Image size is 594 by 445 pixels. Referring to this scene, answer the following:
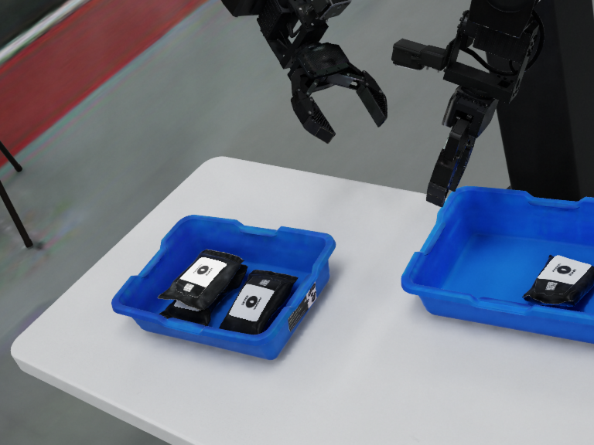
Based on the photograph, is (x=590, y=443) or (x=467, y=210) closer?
(x=590, y=443)

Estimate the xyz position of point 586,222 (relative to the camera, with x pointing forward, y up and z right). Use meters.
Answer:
(1.421, 0.001, 0.429)

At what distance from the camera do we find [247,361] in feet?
4.800

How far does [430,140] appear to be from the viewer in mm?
3111

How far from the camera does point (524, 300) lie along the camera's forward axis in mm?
1393

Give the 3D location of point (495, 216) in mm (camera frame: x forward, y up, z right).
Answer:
(1502, 9, 311)

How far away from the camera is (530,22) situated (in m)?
1.230

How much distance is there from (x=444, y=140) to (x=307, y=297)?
67.74 inches

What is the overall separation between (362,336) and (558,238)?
1.102ft

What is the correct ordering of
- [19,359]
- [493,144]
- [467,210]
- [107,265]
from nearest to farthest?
1. [467,210]
2. [19,359]
3. [107,265]
4. [493,144]

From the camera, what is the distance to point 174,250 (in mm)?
1647

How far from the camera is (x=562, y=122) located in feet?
5.808

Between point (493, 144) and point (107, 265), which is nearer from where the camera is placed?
point (107, 265)

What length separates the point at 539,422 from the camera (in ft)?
4.019

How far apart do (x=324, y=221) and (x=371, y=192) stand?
0.102m

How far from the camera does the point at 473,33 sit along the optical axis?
4.098ft

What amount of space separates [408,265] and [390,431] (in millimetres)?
253

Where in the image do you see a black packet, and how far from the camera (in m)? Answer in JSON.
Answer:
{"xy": [573, 275], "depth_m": 1.355}
